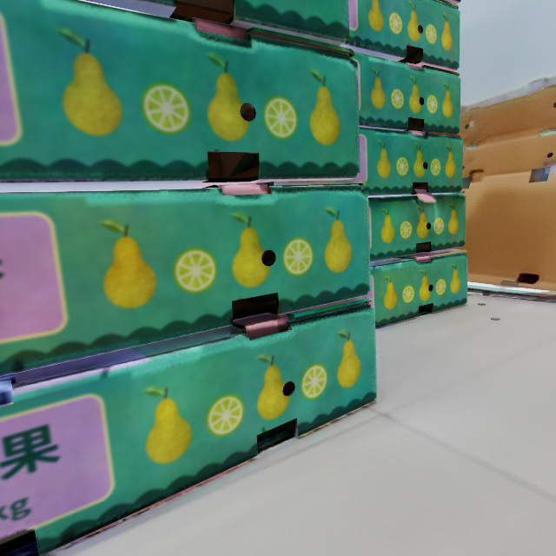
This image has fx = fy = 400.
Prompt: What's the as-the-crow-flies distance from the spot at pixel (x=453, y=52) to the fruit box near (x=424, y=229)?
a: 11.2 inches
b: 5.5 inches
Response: a

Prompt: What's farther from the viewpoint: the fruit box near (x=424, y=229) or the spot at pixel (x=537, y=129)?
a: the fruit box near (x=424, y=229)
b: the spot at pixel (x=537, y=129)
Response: b

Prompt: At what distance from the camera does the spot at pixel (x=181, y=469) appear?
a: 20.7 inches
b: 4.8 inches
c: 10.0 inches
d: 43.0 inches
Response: c

